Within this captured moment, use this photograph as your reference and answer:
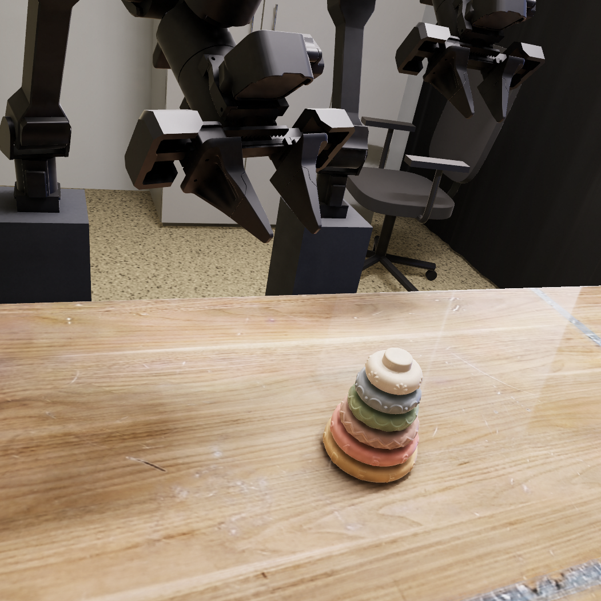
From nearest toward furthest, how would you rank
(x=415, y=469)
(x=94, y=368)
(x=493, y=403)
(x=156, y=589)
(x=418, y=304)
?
1. (x=156, y=589)
2. (x=415, y=469)
3. (x=94, y=368)
4. (x=493, y=403)
5. (x=418, y=304)

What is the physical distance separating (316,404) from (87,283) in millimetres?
513

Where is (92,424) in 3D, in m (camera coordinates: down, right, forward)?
(0.115, -0.192, 0.524)

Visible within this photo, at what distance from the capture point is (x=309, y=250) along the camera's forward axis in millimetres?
1046

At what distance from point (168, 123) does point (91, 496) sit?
29.8 centimetres

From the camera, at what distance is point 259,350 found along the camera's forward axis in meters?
0.666

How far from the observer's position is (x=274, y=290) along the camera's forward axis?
3.867 feet

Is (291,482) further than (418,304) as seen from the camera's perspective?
No

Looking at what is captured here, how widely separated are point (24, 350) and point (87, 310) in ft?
0.317

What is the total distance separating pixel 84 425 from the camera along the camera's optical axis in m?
0.521

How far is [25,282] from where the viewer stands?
89.6cm

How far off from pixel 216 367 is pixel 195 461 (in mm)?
138

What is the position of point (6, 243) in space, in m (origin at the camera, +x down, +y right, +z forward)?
(-0.084, -0.438, 0.854)

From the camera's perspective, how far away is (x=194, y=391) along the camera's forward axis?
1.921 ft

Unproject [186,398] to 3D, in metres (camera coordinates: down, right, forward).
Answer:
(0.100, -0.116, 0.574)

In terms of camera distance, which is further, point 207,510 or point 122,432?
point 122,432

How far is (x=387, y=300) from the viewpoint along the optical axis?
82.6 centimetres

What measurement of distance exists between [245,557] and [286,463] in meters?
0.106

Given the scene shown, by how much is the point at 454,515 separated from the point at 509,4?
0.544 meters

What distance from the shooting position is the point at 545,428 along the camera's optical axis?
0.628 metres

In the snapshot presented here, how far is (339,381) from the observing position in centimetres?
64.1

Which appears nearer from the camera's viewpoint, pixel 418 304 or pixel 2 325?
pixel 2 325

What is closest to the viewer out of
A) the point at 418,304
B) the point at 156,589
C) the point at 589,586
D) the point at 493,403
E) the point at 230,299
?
the point at 156,589
